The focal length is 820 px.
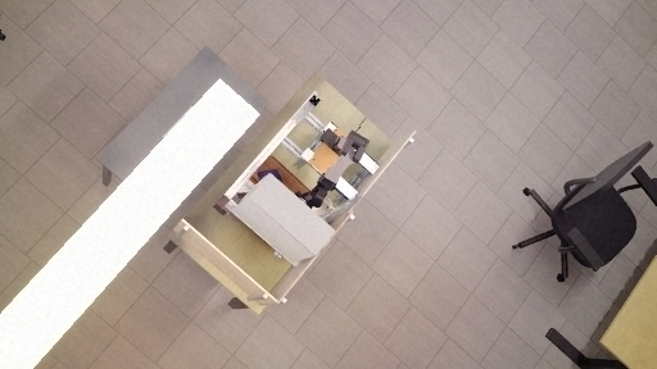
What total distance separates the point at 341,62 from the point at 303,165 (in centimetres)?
126.9

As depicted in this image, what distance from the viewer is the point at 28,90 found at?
453.3cm

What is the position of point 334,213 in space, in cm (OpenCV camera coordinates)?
(2.6, 12.9, 364.7)

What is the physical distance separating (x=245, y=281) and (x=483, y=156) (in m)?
2.170

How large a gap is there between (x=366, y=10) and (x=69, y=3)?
1.794 metres

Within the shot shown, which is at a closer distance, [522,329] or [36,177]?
[36,177]

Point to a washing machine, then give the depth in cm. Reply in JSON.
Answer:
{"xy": [259, 205], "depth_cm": 340.6}

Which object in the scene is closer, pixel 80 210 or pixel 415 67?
pixel 80 210

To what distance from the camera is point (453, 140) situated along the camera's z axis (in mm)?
5195

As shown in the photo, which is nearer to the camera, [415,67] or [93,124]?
[93,124]

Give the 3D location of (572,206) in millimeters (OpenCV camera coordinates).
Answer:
(1345, 124, 4487)

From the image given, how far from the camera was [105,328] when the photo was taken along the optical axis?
14.579 ft

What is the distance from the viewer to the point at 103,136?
4604 millimetres

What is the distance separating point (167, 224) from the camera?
15.165 feet

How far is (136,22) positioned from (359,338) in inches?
89.55

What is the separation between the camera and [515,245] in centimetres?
514.1

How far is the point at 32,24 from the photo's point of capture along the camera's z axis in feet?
15.078

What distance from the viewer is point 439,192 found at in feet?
16.767
